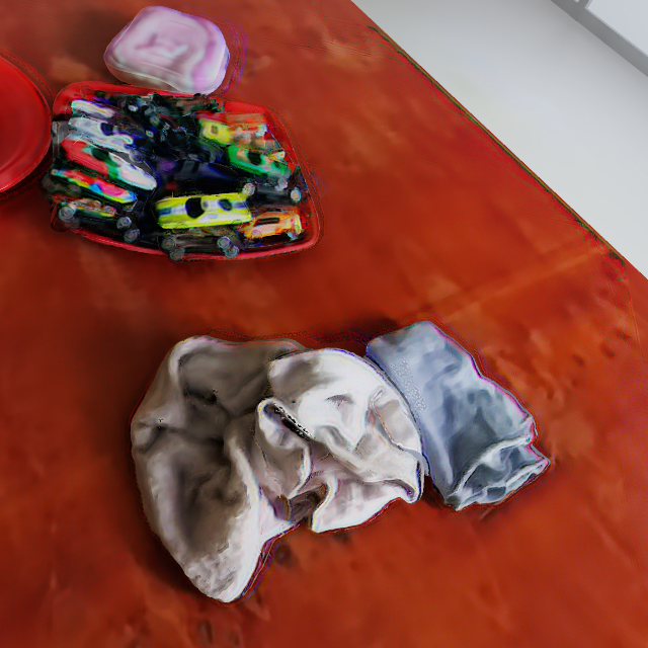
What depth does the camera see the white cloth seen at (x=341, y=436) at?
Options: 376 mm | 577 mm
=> 376 mm
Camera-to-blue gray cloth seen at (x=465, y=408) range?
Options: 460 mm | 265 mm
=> 460 mm
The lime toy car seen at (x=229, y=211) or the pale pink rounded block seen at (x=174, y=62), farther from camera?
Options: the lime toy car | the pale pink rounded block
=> the pale pink rounded block
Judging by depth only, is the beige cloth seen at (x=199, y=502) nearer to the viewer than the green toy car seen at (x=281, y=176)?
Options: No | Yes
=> Yes
